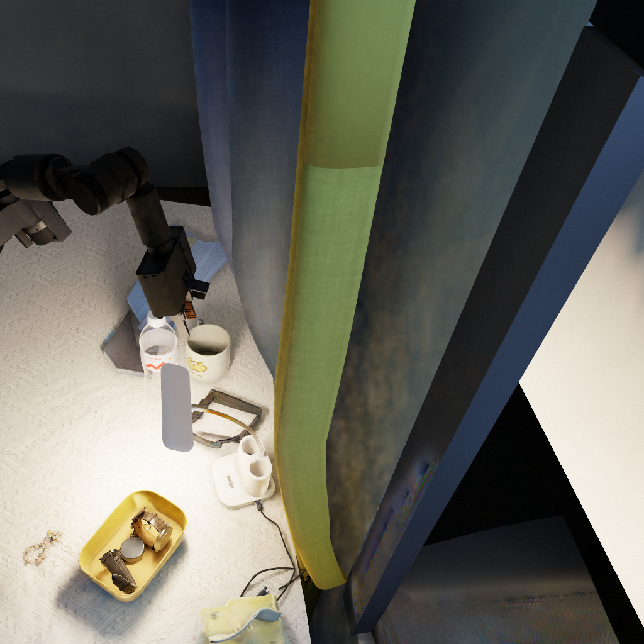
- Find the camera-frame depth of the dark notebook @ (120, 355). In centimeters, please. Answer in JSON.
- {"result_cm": 127.6}
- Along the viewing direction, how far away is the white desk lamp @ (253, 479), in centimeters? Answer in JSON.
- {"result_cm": 108.0}
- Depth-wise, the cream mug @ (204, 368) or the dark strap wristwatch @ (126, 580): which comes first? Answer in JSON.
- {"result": "dark strap wristwatch"}
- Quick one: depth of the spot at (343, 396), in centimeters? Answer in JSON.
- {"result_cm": 112.2}
